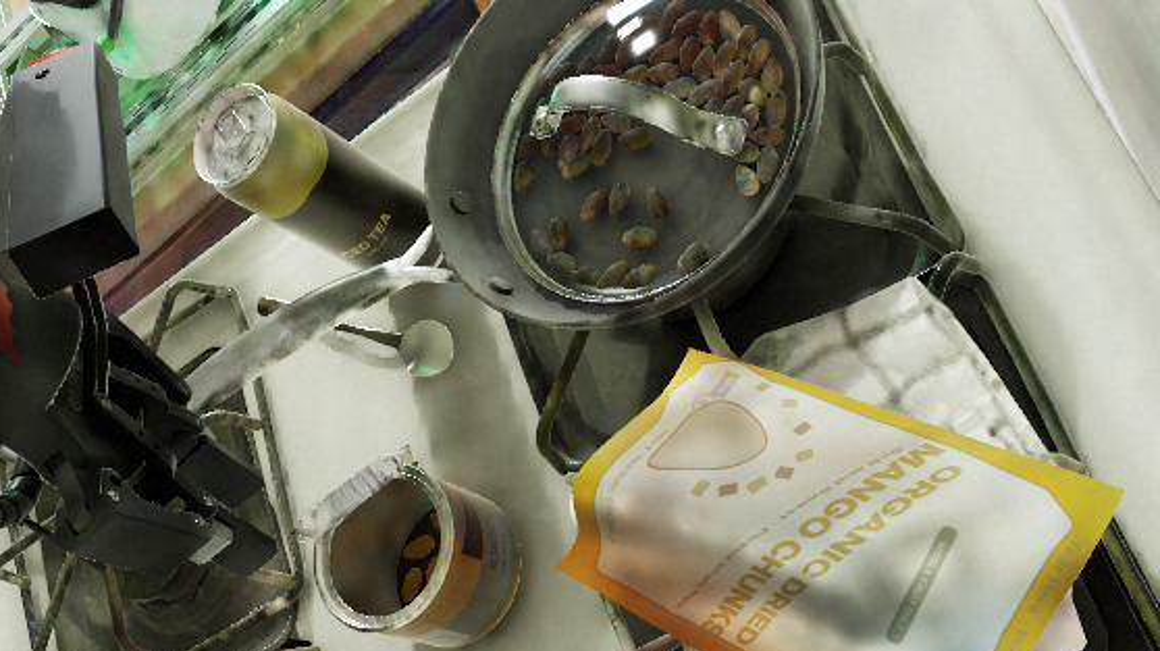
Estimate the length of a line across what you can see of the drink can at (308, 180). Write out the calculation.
Real span ≈ 5.5 cm
Opposite edges: (279, 226), (338, 135)
Span in pixels = sqrt((338 - 279)^2 + (226 - 135)^2) = 108 px
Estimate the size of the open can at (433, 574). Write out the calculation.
Real span ≈ 10.8 cm
Opposite edges: (322, 499), (500, 619)
Span in pixels = sqrt((500 - 322)^2 + (619 - 499)^2) = 215 px
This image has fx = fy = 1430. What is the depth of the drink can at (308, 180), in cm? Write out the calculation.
Depth = focal length * real span / span in pixels = 1430 * 5.5 / 108 = 72.8 cm
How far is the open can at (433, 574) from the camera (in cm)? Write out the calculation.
Depth = focal length * real span / span in pixels = 1430 * 10.8 / 215 = 71.8 cm
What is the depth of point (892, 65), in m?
0.676
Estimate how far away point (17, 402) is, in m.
0.522
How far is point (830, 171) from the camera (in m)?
0.702
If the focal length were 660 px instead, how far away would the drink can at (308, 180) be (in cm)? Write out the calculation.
Depth = focal length * real span / span in pixels = 660 * 5.5 / 108 = 33.6 cm
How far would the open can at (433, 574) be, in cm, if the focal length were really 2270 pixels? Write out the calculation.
Depth = focal length * real span / span in pixels = 2270 * 10.8 / 215 = 114.0 cm
